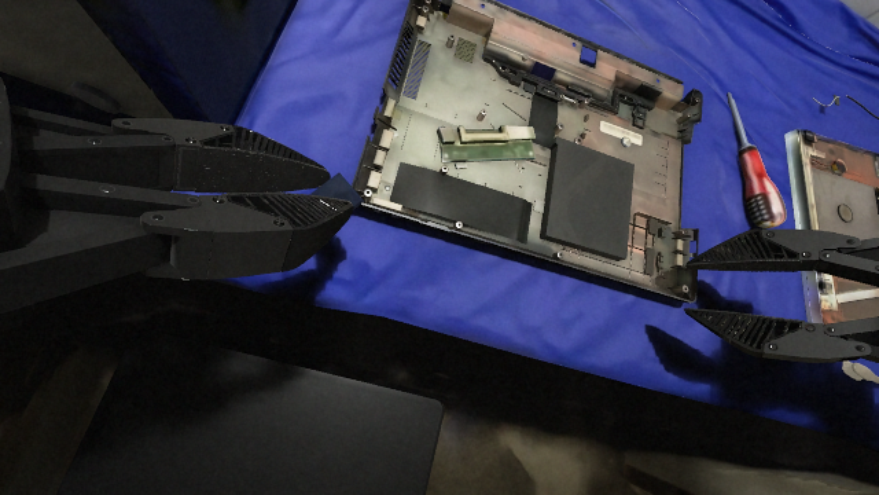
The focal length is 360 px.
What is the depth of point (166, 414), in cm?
61.1
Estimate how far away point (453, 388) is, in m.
1.012
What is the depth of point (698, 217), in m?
0.392
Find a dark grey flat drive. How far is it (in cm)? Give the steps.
Pixel: (592, 197)
Edges: (582, 251), (593, 149)
Span in the image = sqrt((593 - 582)^2 + (251 - 149)^2) = 103 px
Real span ≈ 10.2 cm
Depth = focal length * real span / span in the image = 360 * 10.2 / 103 = 35.7 cm
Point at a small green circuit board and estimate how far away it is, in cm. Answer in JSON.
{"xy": [452, 147], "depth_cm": 32.7}
